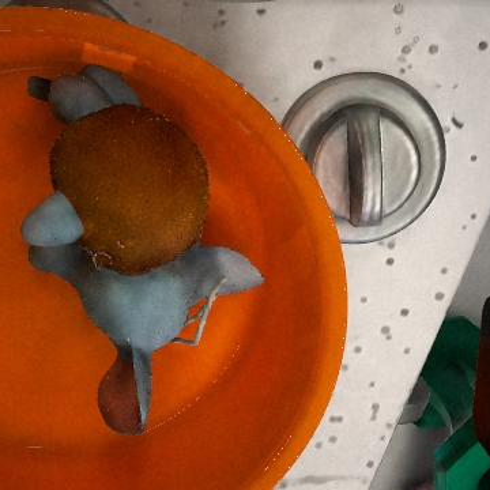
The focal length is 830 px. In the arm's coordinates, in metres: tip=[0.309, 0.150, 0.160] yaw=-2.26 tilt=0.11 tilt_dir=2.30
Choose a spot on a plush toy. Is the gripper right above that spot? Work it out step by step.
Plush toy: at (142, 248)
Spot straight below the gripper: (171, 188)
Offset right in the image ≈ -0.007 m
Offset up in the image ≈ -0.014 m
Image right, in the arm's axes = (cos(yaw), sin(yaw)) = (cos(-2.26), sin(-2.26)) = (-0.636, -0.772)
Image up, in the arm's axes = (-sin(yaw), cos(yaw)) = (0.772, -0.636)
Move = offset right * image right + offset up * image up = -0.007 * (-0.636, -0.772) + (-0.014) * (0.772, -0.636) = (-0.006, 0.014) m
Goal = tip + move = (0.309, 0.150) + (-0.006, 0.014) = (0.303, 0.164) m
Distance to move = sqrt((-0.006)^2 + 0.014^2) = 0.015 m
Lined up (within 0.02 m)? 0.015 < 0.02, so yes
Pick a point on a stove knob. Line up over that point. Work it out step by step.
Stove knob: at (379, 161)
Spot straight below the gripper: (171, 188)
Offset right in the image ≈ 0.060 m
Offset up in the image ≈ -0.004 m
Image right, in the arm's axes = (cos(yaw), sin(yaw)) = (cos(-2.26), sin(-2.26)) = (-0.636, -0.772)
Image up, in the arm's axes = (-sin(yaw), cos(yaw)) = (0.772, -0.636)
Move = offset right * image right + offset up * image up = 0.060 * (-0.636, -0.772) + (-0.004) * (0.772, -0.636) = (-0.041, -0.044) m
Goal = tip + move = (0.309, 0.150) + (-0.041, -0.044) = (0.268, 0.106) m
Distance to move = sqrt((-0.041)^2 + (-0.044)^2) = 0.060 m
Lined up before the move (within 0.02 m)? 0.060 >= 0.02, so no
